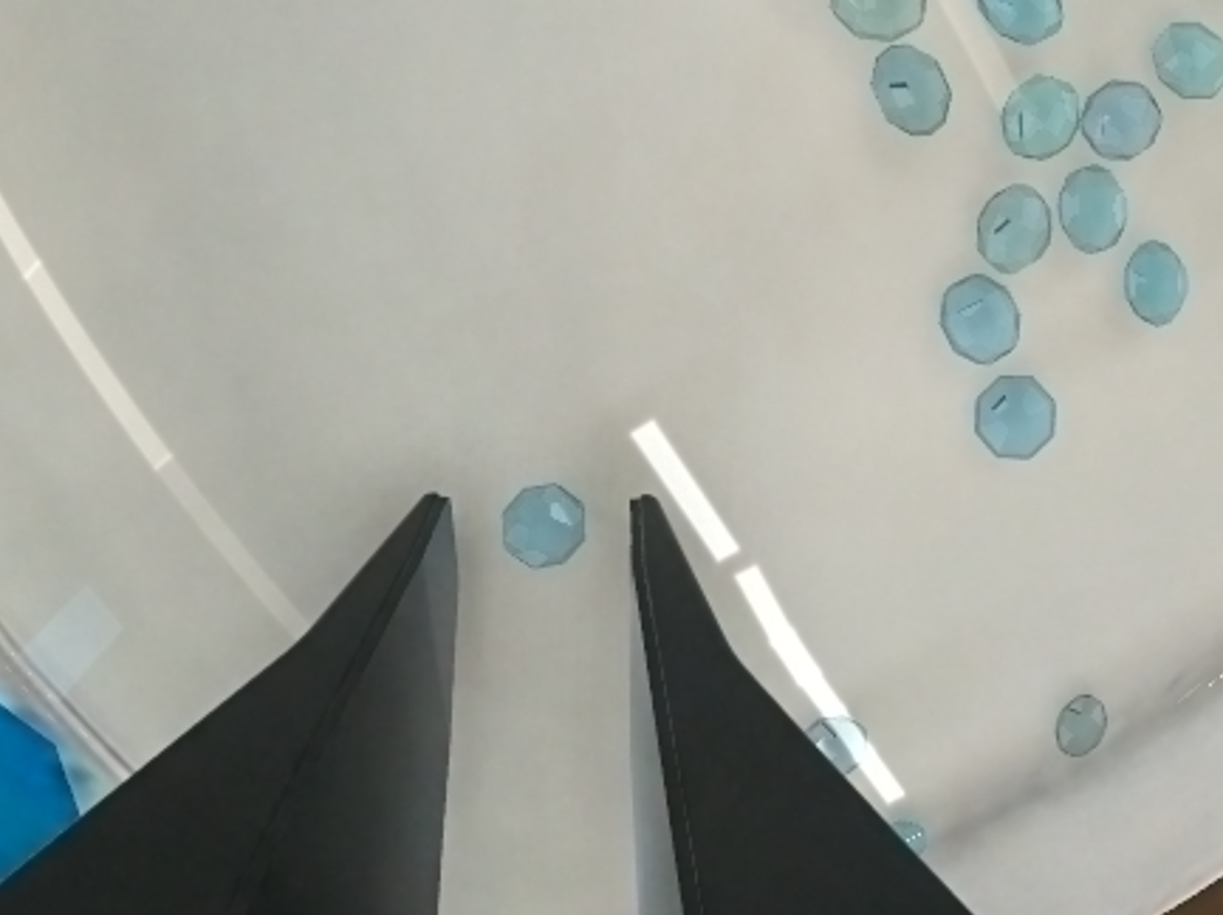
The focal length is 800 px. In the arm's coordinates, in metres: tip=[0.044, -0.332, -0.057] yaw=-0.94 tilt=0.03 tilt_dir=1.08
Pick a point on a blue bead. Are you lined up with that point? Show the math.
Blue bead: at (1015, 419)
Going straight down, the gripper lands at: (548, 507)
Gap right in the image ≈ 0.057 m
Gap up in the image ≈ 0.012 m
Image right, in the arm's axes = (cos(yaw), sin(yaw)) = (cos(-0.94), sin(-0.94)) = (0.590, -0.808)
Image up, in the arm's axes = (-sin(yaw), cos(yaw)) = (0.808, 0.590)
Move = gap right × image right + gap up × image up = 0.057 × (0.590, -0.808) + 0.012 × (0.808, 0.590) = (0.043, -0.039) m
Target = tip + move = (0.044, -0.332) + (0.043, -0.039) = (0.087, -0.371) m
Distance to move = √(0.043² + (-0.039)²) = 0.058 m
Lined up (within 0.02 m)? 0.058 ≥ 0.02, so no
